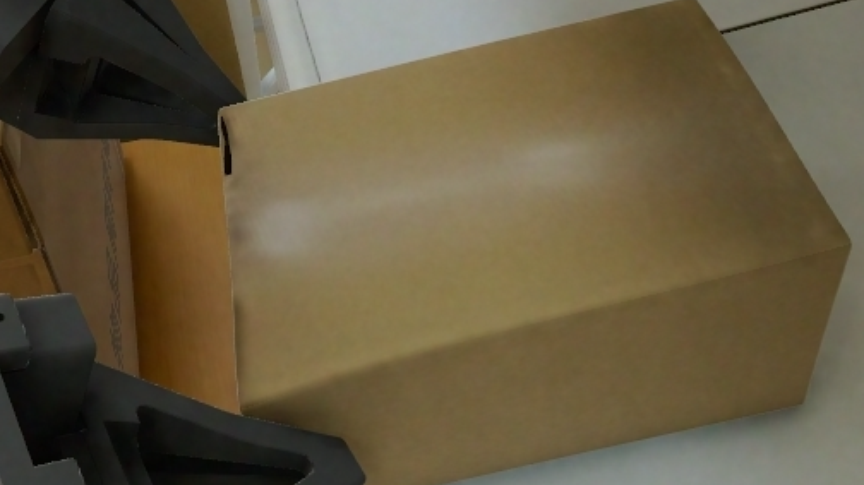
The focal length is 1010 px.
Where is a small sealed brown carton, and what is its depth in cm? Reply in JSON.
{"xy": [487, 319], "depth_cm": 26.7}
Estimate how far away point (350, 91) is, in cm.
33.2
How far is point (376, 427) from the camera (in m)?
0.283
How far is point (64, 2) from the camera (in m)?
0.305
